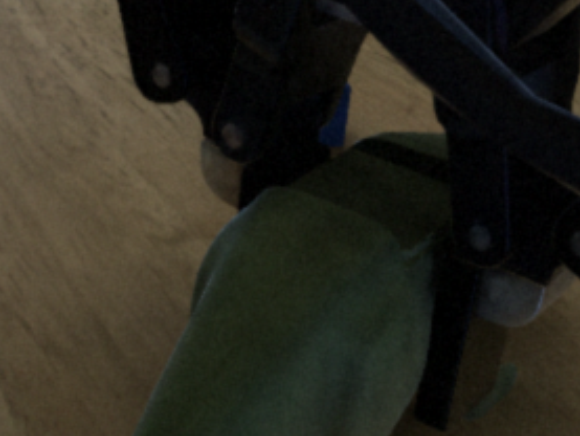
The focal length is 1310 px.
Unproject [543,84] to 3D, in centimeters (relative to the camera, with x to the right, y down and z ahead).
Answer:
(4.3, -2.3, 22.0)

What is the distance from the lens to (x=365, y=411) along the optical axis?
0.222m

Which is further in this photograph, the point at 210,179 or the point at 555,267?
the point at 210,179

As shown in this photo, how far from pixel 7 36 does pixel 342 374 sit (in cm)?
25.4

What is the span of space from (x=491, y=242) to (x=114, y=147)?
174 mm

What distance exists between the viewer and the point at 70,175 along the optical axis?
354mm

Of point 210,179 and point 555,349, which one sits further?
point 555,349

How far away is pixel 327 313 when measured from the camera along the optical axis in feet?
0.711

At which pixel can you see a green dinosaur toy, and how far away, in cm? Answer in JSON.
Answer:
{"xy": [327, 357], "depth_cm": 21.7}

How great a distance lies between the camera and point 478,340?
240mm

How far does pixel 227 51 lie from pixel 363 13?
157 millimetres

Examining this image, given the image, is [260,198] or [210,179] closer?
[260,198]

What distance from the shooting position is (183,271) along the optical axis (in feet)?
1.036

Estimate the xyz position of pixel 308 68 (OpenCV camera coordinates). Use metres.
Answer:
(0.003, -0.027, 0.240)

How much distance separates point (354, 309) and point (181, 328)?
0.275 feet

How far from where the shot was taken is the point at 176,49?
9.76 inches

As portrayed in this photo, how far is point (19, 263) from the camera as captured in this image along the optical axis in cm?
31.2

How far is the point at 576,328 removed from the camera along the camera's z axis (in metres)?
0.311
